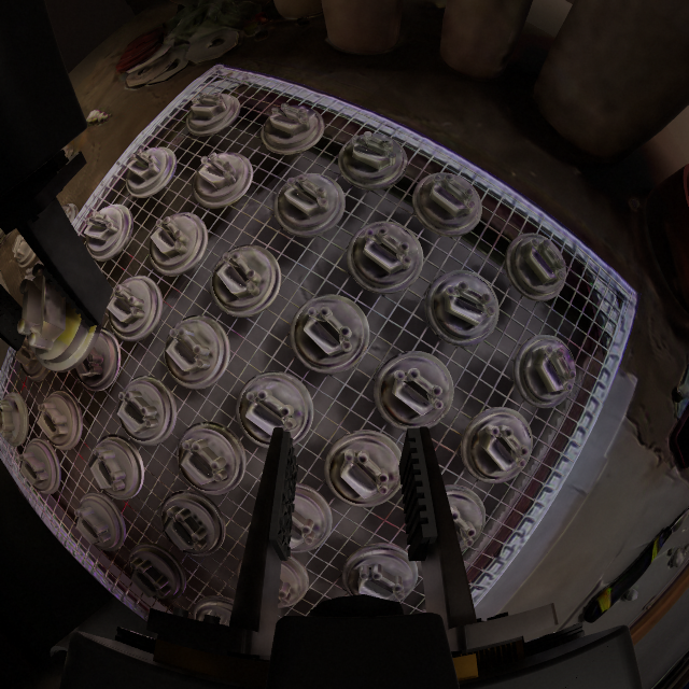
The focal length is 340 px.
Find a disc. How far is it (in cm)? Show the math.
Position in the image: (412, 387)
Edge pixels: (373, 395), (453, 385)
Size in the image = √((453 - 373)² + (395 - 385)²) = 81 px
True size ≈ 6.7 cm
Depth = focal length · true size / size in the image = 340 · 6.7 / 81 = 28.1 cm
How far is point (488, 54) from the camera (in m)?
0.32
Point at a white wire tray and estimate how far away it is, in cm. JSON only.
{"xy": [607, 292], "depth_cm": 27.3}
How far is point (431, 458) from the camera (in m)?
0.10
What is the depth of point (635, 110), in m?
0.23
